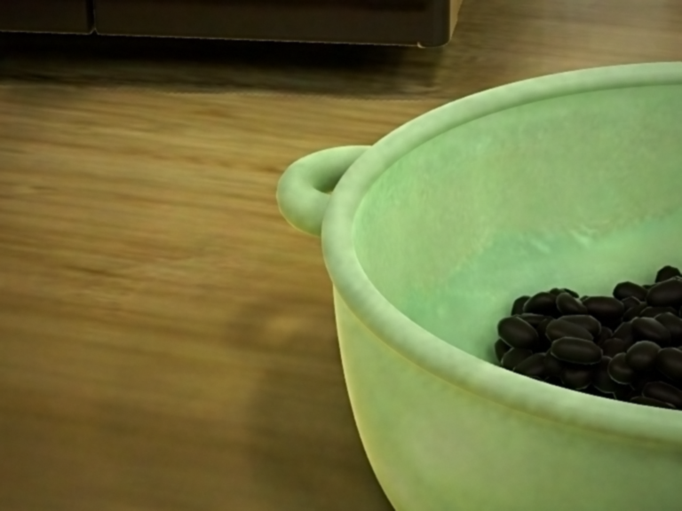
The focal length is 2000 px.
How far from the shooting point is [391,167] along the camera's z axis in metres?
0.405

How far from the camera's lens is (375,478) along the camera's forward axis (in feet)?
1.297

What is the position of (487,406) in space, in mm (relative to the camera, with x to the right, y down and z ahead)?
(24, 25, 326)

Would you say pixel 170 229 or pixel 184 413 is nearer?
pixel 184 413

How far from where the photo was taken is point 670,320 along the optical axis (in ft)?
1.355

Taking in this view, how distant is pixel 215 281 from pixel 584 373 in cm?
10.6

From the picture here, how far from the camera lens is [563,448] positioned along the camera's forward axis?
12.58 inches

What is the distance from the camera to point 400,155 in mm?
407

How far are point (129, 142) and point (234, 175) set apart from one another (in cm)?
3.8

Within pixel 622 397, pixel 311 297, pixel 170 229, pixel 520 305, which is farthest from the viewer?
pixel 170 229

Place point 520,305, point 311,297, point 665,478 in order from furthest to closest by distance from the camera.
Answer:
point 311,297 → point 520,305 → point 665,478

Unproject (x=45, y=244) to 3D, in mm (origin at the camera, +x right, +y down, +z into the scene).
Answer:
(-73, -3, 494)

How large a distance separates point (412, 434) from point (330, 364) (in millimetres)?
93

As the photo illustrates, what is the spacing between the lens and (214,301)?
1.523 ft

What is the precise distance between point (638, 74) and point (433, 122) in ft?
0.171

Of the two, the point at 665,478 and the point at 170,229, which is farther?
the point at 170,229

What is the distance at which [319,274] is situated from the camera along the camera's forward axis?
47.5cm

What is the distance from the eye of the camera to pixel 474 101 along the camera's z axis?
0.424 meters

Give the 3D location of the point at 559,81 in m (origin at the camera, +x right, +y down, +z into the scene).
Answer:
(0.047, -0.038, 0.434)

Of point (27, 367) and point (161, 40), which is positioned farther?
point (161, 40)

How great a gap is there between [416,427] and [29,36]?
1.048 feet

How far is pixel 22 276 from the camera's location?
0.478 meters

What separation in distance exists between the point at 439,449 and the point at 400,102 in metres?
0.242
